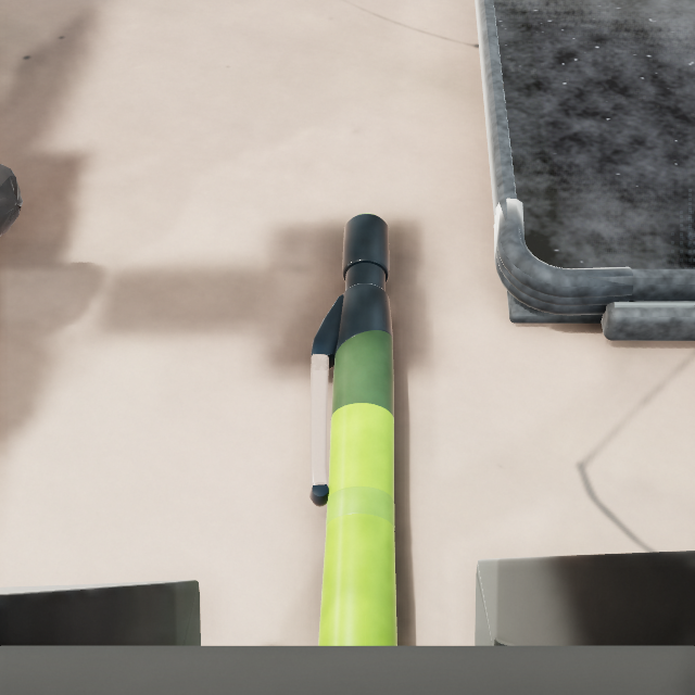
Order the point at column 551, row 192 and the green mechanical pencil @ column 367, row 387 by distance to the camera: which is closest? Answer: the green mechanical pencil @ column 367, row 387
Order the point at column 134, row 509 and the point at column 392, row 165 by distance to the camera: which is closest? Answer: the point at column 134, row 509
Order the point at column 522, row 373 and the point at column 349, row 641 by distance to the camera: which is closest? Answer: the point at column 349, row 641
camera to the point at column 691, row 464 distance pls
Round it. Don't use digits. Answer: fifteen centimetres
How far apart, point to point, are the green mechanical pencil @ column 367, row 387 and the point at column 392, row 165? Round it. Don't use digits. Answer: eight centimetres
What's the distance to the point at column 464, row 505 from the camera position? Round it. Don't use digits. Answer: fourteen centimetres
